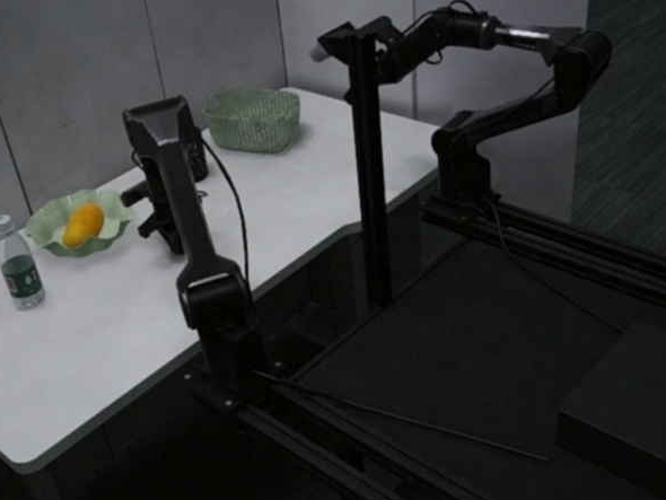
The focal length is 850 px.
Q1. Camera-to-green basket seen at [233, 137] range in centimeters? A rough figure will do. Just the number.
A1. 195

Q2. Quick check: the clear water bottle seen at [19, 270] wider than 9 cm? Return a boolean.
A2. false

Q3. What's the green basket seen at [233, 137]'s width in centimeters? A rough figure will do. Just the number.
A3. 22

